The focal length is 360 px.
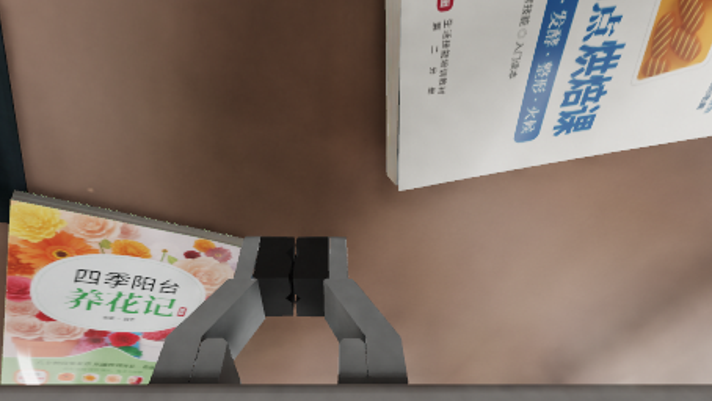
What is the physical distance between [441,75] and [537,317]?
43.5cm

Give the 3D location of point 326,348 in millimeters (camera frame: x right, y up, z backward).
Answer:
(-40, -187, -458)

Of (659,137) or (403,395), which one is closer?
(403,395)

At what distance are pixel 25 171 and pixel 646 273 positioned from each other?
0.649 m

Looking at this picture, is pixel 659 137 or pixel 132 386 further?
pixel 659 137

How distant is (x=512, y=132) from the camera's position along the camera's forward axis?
225 mm

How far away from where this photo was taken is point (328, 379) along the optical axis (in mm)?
518

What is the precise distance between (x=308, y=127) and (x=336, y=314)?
0.587 feet

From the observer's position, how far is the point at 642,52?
21.0 cm

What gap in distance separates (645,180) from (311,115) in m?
0.327

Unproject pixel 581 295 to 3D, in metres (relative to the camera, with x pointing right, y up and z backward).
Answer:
(0.287, -0.122, -0.492)

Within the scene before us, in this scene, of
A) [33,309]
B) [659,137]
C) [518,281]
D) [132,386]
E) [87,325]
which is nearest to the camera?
[132,386]

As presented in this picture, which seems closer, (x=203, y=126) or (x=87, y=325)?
(x=203, y=126)

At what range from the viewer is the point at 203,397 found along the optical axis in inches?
2.42

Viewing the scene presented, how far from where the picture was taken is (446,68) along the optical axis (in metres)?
0.191

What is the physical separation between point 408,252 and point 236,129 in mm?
208

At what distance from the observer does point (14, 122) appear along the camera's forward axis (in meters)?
0.203

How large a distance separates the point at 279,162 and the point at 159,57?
10.1 centimetres

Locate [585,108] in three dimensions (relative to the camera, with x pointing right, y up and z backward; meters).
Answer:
(0.135, 0.055, -0.226)

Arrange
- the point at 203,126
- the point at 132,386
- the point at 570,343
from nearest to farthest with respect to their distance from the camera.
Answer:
the point at 132,386 < the point at 203,126 < the point at 570,343

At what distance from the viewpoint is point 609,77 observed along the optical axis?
0.707 feet

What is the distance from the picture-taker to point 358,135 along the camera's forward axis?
26.3 centimetres

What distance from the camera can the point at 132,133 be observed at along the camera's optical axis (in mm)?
225
